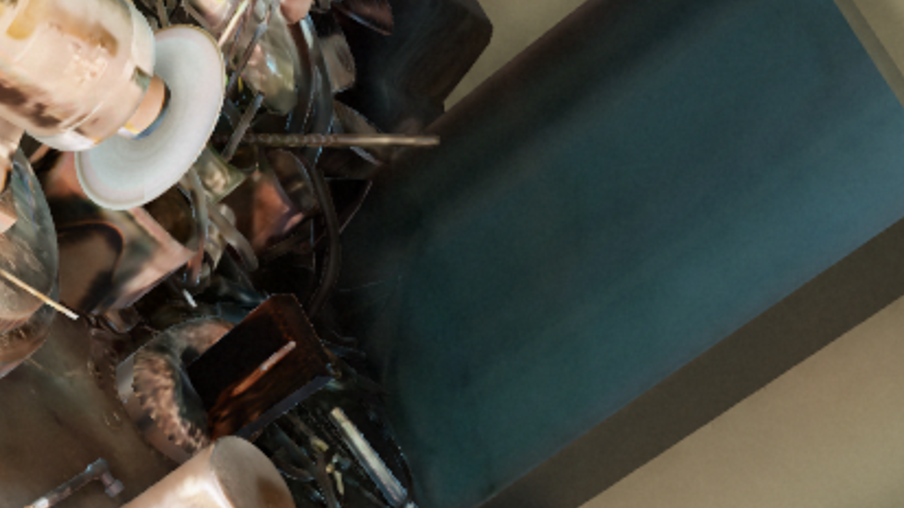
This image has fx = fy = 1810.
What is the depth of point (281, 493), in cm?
181.2
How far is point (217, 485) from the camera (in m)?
1.726
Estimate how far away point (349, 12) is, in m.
2.497
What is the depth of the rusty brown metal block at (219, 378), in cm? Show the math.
Real size ≈ 21.4 cm
Edges: (138, 429), (310, 323)
Apparent size = √((310 - 138)² + (429 - 323)²) = 202 px
Depth = focal length × real size / apparent size = 1810 × 21.4 / 202 = 191.8 cm
